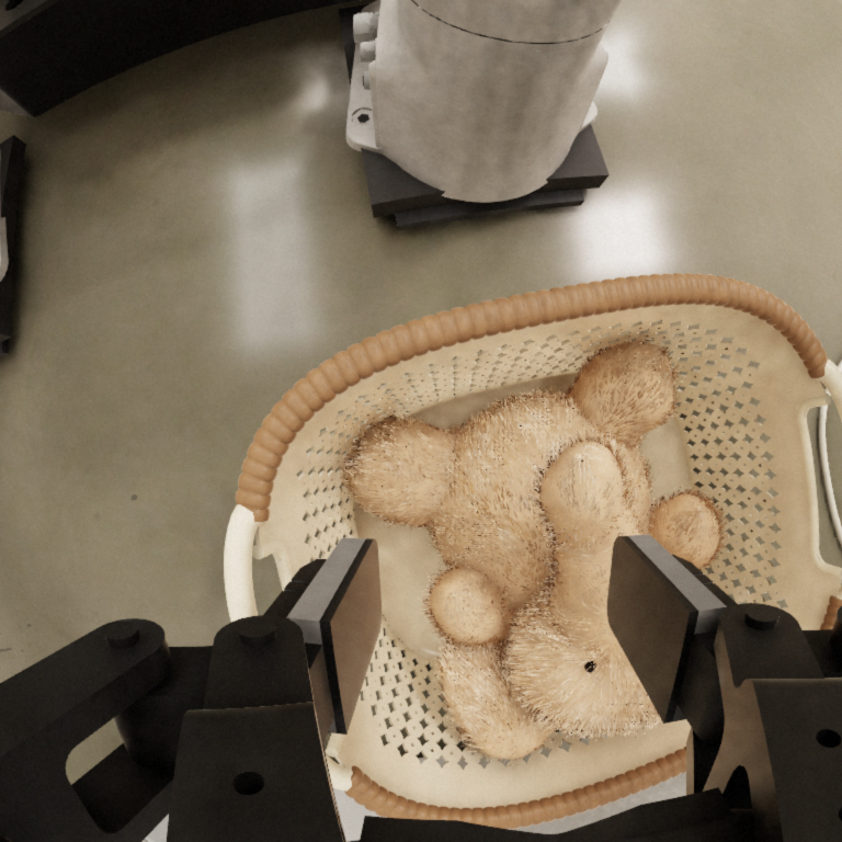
Give me the side offset to the plush toy at (508, 493), measured from the fingertips. Answer in cm. Right by 1.5 centimeters.
you're the gripper. is the surface at (120, 354) less than 20 centimeters from your fingertips? No.
I want to know the distance between the gripper fingertips and the surface at (702, 537). Answer in cm. Approx. 17.8 centimeters.
do i go right to grab the surface at (613, 86)? Yes.
Distance of the plush toy at (508, 493) from the lens, in cm? Approx. 23.8 centimeters.
